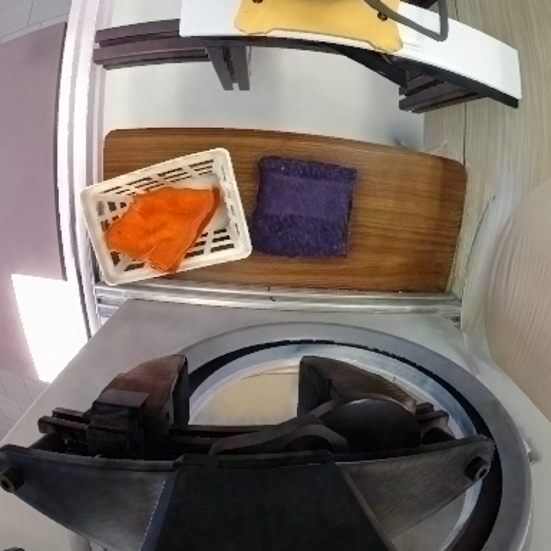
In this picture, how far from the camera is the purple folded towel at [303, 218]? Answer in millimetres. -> Approximately 302 millimetres.
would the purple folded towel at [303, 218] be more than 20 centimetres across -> No
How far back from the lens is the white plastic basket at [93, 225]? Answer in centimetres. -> Approximately 27.8 centimetres.
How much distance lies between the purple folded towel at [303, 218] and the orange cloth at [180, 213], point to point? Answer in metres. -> Around 0.129 metres.
